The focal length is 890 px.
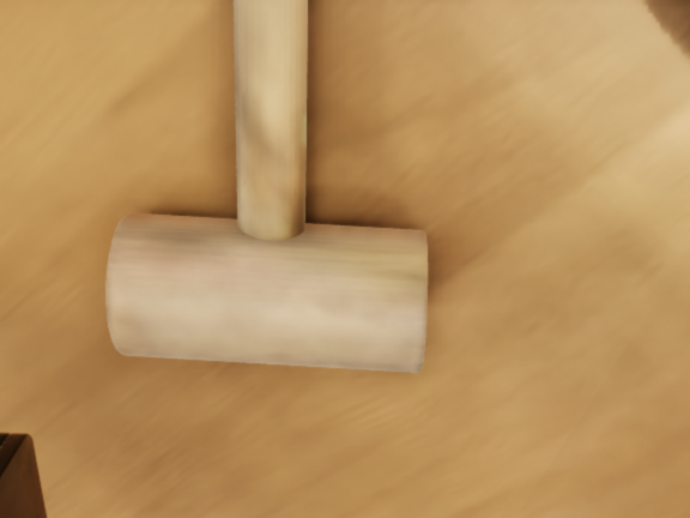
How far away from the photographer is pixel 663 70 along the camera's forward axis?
0.176 meters

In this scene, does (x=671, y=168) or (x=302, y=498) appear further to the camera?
(x=302, y=498)

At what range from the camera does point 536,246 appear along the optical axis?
194mm

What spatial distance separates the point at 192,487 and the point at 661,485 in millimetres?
119

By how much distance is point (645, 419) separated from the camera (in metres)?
0.212

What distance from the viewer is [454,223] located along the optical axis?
7.60 inches

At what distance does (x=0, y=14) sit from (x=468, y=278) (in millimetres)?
111

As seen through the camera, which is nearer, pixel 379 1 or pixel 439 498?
pixel 379 1

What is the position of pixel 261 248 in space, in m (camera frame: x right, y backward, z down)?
(-0.016, -0.175, -0.002)

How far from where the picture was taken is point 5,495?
0.103 metres

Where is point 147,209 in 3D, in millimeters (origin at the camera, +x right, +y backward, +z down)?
(-43, -196, -11)

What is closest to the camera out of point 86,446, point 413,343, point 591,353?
point 413,343

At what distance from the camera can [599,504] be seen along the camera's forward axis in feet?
0.737

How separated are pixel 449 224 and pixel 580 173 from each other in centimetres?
3.0

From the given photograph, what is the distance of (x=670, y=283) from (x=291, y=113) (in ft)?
0.308

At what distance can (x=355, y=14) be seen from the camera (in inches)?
6.89

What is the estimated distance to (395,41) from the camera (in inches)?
6.96
